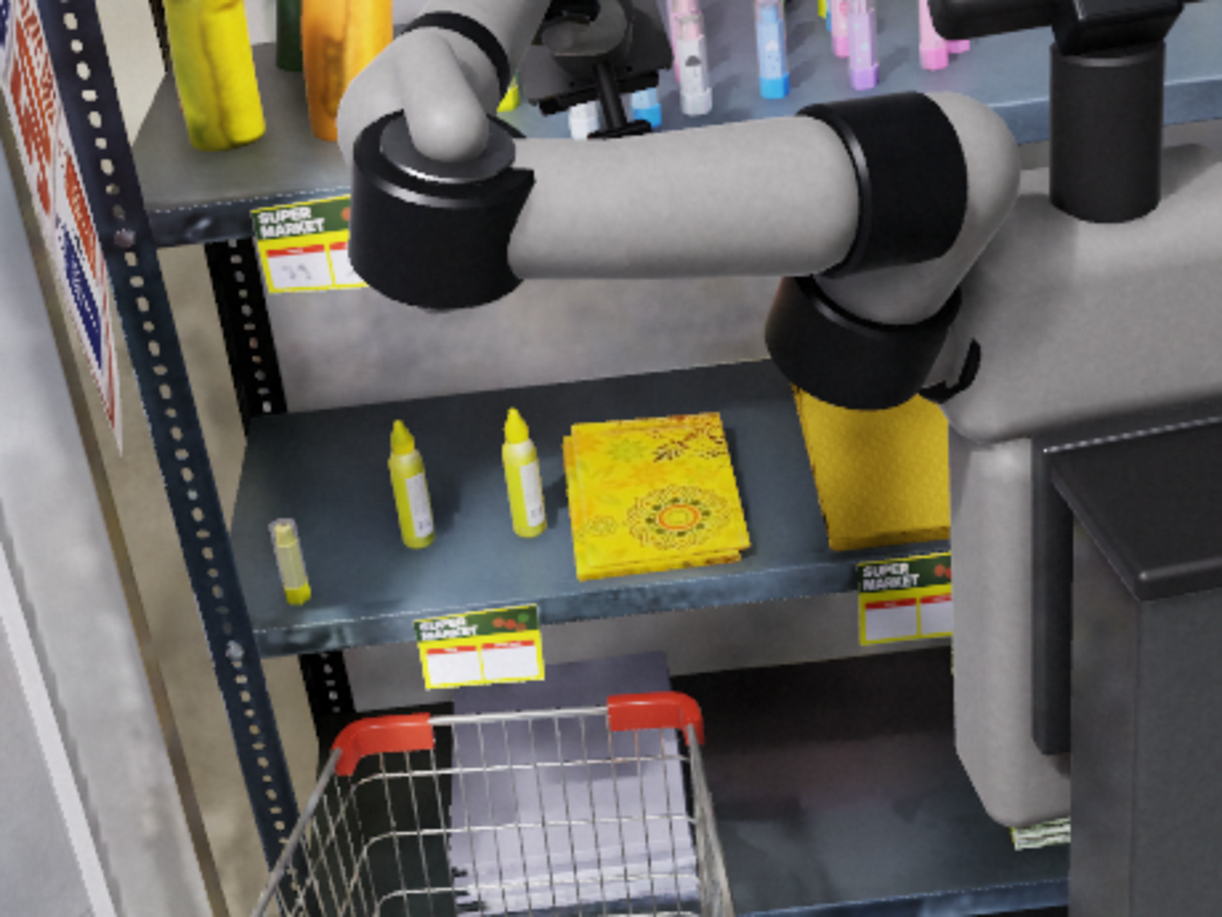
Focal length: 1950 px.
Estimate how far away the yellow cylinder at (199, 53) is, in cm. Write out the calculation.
Physical span ≈ 5.9 cm
Opposite edges: (173, 58), (249, 45)
Span in the image = sqrt((249 - 173)^2 + (58 - 45)^2) = 77 px
Depth = focal length * physical span / span in the image = 1950 * 5.9 / 77 = 149.4 cm
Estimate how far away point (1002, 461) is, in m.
1.109
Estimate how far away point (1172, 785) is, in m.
1.052
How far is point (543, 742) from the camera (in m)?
1.994
